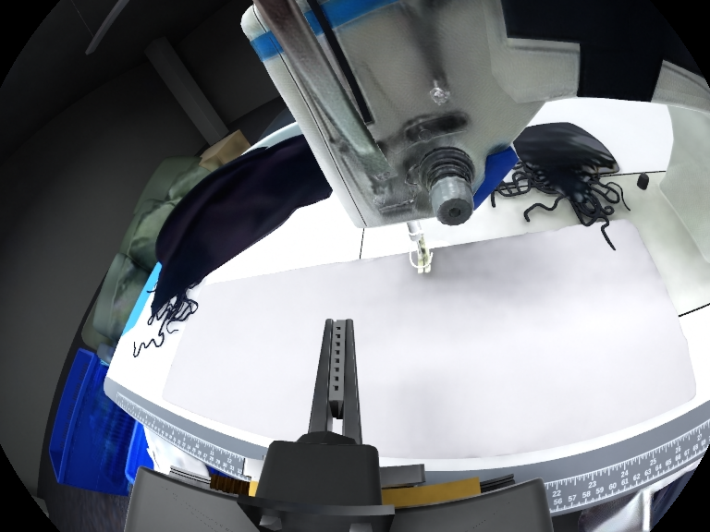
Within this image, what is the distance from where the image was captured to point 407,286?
224 mm

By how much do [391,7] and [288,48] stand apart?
0.135 feet

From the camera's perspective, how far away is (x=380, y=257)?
0.259m

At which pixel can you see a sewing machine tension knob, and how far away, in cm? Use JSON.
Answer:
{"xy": [459, 206], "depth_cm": 9.4}

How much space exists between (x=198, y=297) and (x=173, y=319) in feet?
0.186

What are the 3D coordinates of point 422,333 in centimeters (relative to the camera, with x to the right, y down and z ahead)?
(5.0, 5.0, 19.3)

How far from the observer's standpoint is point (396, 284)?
0.754 ft

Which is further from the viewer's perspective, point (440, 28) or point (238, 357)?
point (238, 357)

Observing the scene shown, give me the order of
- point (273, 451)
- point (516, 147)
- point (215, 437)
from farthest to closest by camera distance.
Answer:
point (516, 147) > point (215, 437) > point (273, 451)

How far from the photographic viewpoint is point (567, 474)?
0.094 meters

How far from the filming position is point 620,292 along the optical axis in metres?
0.138

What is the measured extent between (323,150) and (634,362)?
0.237m

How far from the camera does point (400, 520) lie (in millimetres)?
51

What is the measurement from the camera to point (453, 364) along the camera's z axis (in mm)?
170

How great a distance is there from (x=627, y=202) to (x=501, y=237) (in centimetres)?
15.9

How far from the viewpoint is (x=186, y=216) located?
0.475m

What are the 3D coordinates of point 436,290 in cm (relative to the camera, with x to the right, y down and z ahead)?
(6.5, 2.0, 21.1)

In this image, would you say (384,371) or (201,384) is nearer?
(384,371)
